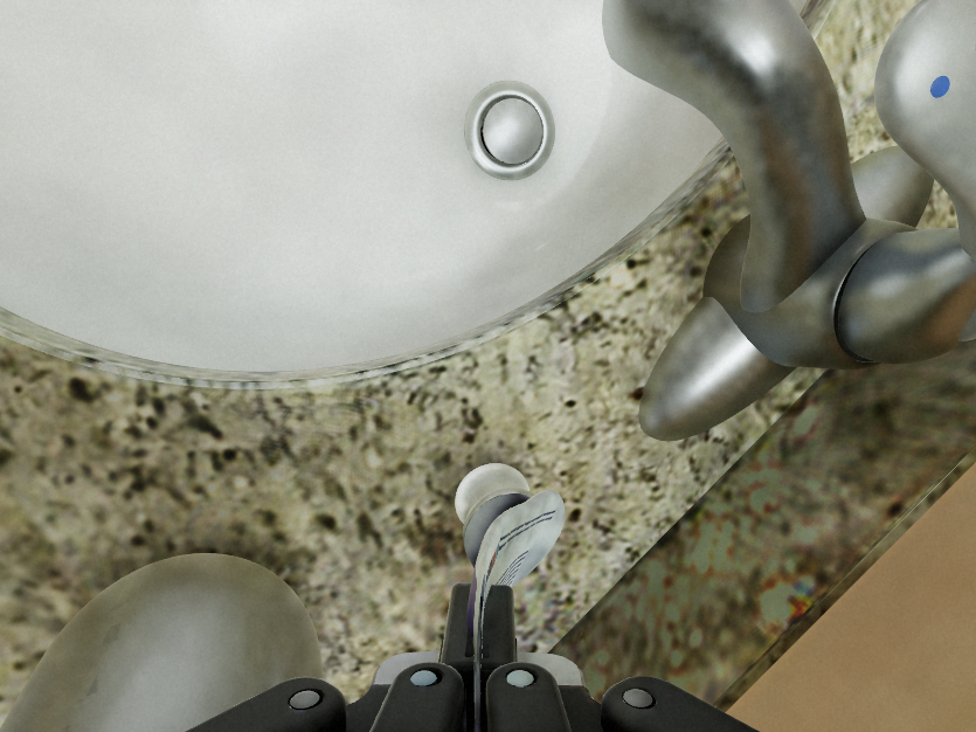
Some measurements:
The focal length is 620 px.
Need the left-right offset of the sink drain stopper wrt the fingertips.
0.7 cm right, approximately.
How big is the gap between the gripper tips and the silver faucet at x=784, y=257?
14.6 cm, roughly.
Looking through the wrist camera, do I go up or down to face the sink drain stopper head-on?
Should be up.
Would a 40 cm advance of the TCP along its approach vector fall short of the sink drain stopper? Return a boolean.
False
